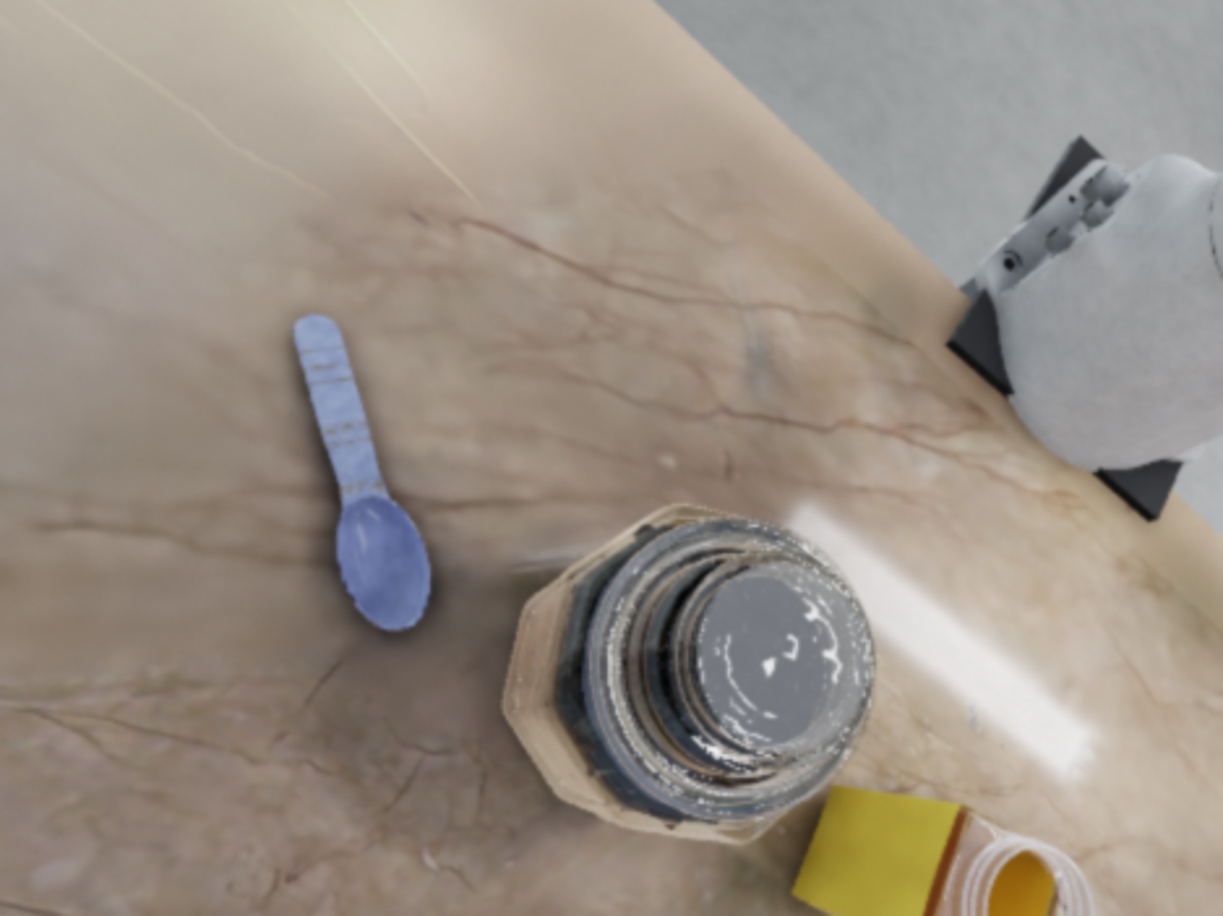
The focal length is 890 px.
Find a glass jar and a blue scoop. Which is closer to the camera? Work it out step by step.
Glass jar: at (559, 627), depth ≈ 29.4 cm
Blue scoop: at (389, 583), depth ≈ 38.1 cm
Compare the depths: 29.4 < 38.1
Closer: glass jar
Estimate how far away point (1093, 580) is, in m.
0.523
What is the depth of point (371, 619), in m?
0.363
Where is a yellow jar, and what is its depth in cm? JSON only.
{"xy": [992, 875], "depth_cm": 31.0}
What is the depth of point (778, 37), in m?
1.511
